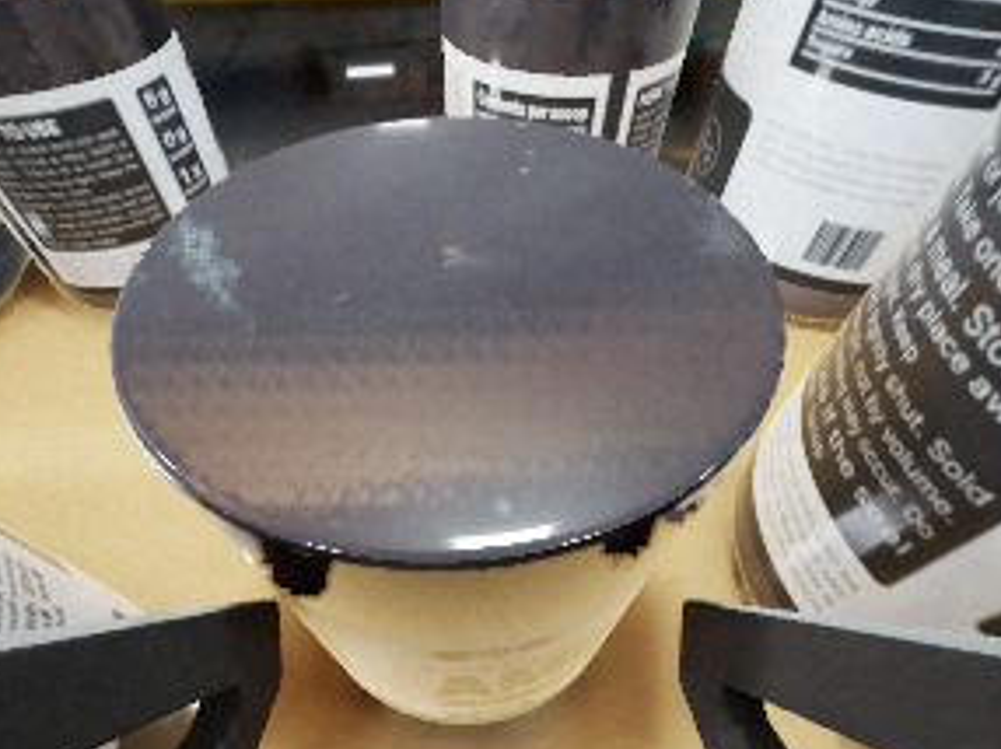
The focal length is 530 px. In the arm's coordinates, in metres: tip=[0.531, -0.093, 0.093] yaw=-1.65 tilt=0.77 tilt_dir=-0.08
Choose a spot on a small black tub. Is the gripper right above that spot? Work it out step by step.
Small black tub: at (131, 173)
Where the gripper would land: (479, 710)
Offset right in the picture ≈ -0.127 m
Offset up in the picture ≈ 0.168 m
Picture right, in the arm's axes = (cos(yaw), sin(yaw)) = (cos(-1.65), sin(-1.65)) = (-0.079, -0.997)
Picture up, in the arm's axes = (-sin(yaw), cos(yaw)) = (0.997, -0.079)
Move = offset right * picture right + offset up * picture up = -0.127 * (-0.079, -0.997) + 0.168 * (0.997, -0.079) = (0.178, 0.113) m
Target = tip + move = (0.531, -0.093) + (0.178, 0.113) = (0.709, 0.020) m
Length of the move = sqrt(0.178^2 + 0.113^2) = 0.211 m
Lined up (within 0.02 m)? 0.211 >= 0.02, so no
